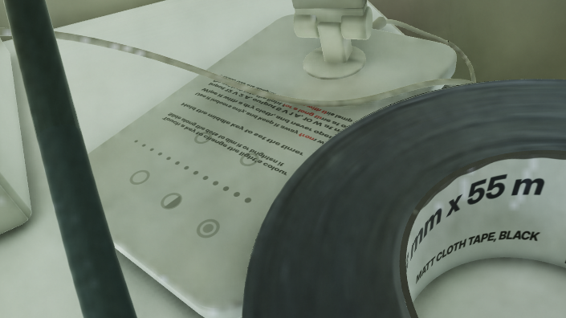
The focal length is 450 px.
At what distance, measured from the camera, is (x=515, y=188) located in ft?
0.442

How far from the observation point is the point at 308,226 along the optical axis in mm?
119

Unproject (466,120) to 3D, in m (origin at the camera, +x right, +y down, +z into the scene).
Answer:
(0.057, -0.012, 0.140)

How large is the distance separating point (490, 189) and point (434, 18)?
38.6 centimetres

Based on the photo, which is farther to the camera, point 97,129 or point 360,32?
point 97,129

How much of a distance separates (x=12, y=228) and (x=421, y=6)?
0.414 m

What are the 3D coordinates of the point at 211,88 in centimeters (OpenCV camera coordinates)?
(-3.9, -3.8, 24.4)

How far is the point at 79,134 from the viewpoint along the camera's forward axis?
0.094 metres

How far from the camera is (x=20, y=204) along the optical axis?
7.86 inches

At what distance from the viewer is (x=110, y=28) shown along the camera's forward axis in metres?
0.351

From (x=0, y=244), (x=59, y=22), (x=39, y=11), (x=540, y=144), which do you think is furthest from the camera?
(x=59, y=22)

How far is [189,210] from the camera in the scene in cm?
18.0

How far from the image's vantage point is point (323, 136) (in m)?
0.201

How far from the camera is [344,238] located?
115mm

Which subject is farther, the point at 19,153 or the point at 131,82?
the point at 131,82

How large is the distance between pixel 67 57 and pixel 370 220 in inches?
11.36

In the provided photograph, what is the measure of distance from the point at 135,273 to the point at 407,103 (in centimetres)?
12.1

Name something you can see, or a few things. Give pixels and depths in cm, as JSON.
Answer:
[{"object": "dark green cord", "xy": [79, 231], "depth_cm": 8.4}]
